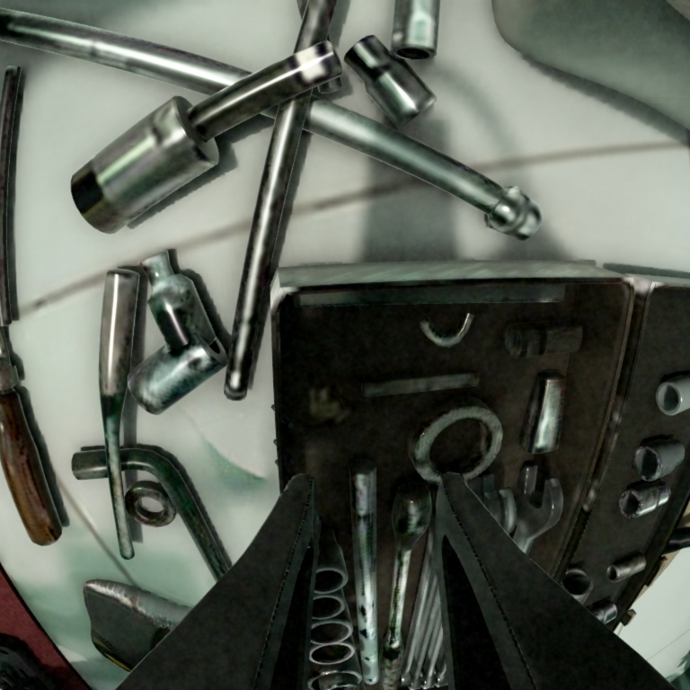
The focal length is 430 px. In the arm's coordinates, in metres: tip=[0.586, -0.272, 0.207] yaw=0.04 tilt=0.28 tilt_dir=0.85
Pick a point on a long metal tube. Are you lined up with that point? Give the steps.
Long metal tube: at (78, 42)
Where the gripper would land: (320, 343)
Offset right in the picture ≈ -0.100 m
Offset up in the picture ≈ 0.140 m
Picture right, in the arm's axes = (cos(yaw), sin(yaw)) = (cos(0.04), sin(0.04)) = (0.999, 0.040)
Picture up, in the arm's axes = (-sin(yaw), cos(yaw)) = (-0.040, 0.999)
Move = offset right × picture right + offset up × picture up = -0.100 × (0.999, 0.040) + 0.140 × (-0.040, 0.999) = (-0.106, 0.136) m
Goal = tip + move = (0.586, -0.272) + (-0.106, 0.136) = (0.480, -0.136) m
Length of the move = √((-0.106)² + 0.136²) = 0.172 m
Lined up (within 0.02 m)? 0.172 ≥ 0.02, so no
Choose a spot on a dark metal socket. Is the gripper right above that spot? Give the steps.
Dark metal socket: at (380, 74)
Where the gripper would land: (320, 343)
Offset right in the picture ≈ 0.023 m
Offset up in the picture ≈ 0.116 m
Picture right, in the arm's axes = (cos(yaw), sin(yaw)) = (cos(0.04), sin(0.04)) = (0.999, 0.040)
Picture up, in the arm's axes = (-sin(yaw), cos(yaw)) = (-0.040, 0.999)
Move = offset right × picture right + offset up × picture up = 0.023 × (0.999, 0.040) + 0.116 × (-0.040, 0.999) = (0.018, 0.117) m
Goal = tip + move = (0.586, -0.272) + (0.018, 0.117) = (0.604, -0.155) m
Length of the move = √(0.018² + 0.117²) = 0.118 m
Lined up (within 0.02 m)? 0.118 ≥ 0.02, so no
